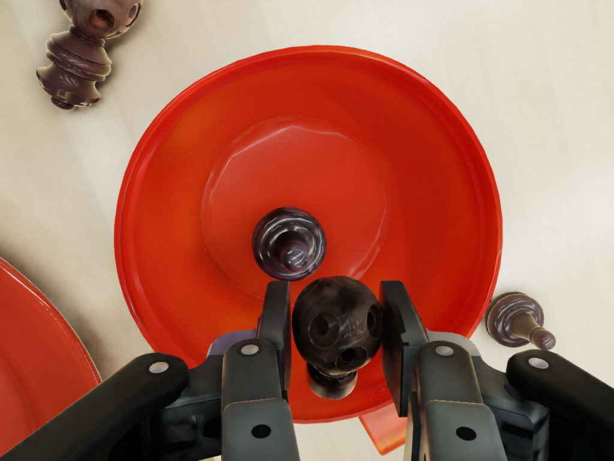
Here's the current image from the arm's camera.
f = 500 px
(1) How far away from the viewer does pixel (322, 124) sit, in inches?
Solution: 9.7
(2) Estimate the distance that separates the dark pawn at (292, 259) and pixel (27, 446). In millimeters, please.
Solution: 140
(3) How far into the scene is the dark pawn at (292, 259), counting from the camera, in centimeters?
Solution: 21.4
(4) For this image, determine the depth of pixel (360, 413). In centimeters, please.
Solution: 19.0
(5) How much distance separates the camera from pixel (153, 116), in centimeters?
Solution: 23.8
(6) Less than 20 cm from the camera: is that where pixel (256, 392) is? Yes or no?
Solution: Yes
